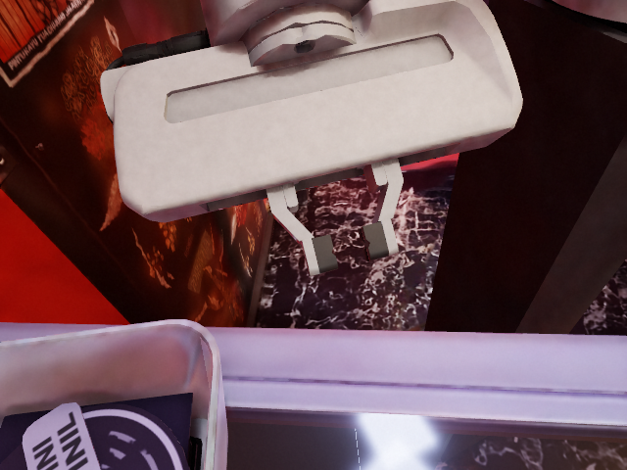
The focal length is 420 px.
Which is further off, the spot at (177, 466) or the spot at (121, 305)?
Comparing the spot at (177, 466) with the spot at (121, 305), the object at greater depth is the spot at (121, 305).
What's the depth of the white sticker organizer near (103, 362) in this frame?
The white sticker organizer near (103, 362) appears at a camera distance of 110 millimeters.
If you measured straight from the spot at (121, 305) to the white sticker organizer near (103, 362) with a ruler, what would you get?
The actual distance between the spot at (121, 305) and the white sticker organizer near (103, 362) is close to 600 millimeters.
